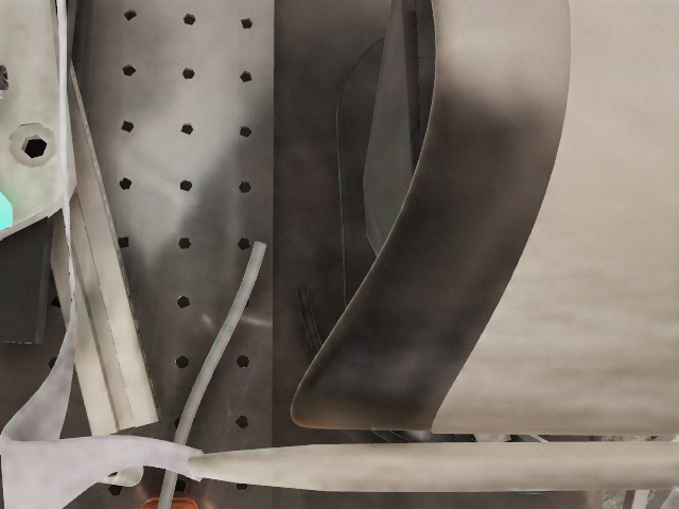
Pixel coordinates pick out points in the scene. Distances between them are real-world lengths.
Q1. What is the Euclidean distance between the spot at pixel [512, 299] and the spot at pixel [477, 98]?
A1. Approximately 1.6 inches.

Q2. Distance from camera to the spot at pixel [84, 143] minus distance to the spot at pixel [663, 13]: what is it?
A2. Approximately 6.0 inches.

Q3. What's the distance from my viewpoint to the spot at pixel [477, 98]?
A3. Approximately 5.8 inches.

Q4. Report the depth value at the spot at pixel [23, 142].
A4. Approximately 10.7 inches.

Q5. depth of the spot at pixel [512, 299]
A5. Approximately 5.6 inches.

